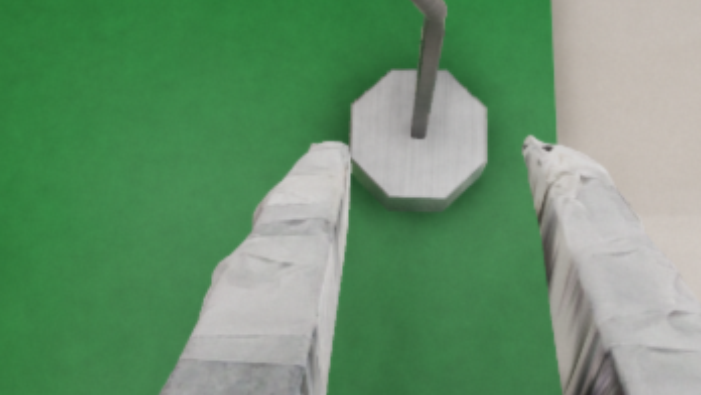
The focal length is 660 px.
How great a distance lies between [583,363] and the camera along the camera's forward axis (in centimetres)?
8.4

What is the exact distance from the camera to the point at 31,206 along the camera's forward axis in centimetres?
21.1

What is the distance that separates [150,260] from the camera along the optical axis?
0.205m

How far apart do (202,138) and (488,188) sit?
9.2cm

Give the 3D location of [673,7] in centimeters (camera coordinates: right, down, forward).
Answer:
(11.2, -6.6, 22.7)

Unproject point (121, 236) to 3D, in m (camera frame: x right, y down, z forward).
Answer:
(-0.070, 0.012, 0.207)

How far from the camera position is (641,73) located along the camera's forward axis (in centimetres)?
22.2

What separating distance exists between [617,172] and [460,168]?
0.060 metres

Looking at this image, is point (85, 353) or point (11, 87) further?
point (11, 87)

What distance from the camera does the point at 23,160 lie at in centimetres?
21.5

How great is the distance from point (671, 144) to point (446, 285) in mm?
90

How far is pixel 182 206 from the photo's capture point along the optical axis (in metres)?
0.209

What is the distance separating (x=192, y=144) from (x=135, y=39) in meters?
0.042

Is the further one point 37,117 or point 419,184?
point 37,117

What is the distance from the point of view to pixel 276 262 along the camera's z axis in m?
0.090

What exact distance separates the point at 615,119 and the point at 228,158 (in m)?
0.127

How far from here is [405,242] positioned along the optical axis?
0.202 metres

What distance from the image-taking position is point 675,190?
211mm

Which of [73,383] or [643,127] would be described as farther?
[643,127]

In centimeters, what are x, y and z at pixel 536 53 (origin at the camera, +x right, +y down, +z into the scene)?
(6.1, -4.7, 21.6)

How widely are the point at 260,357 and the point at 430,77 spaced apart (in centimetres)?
9.4
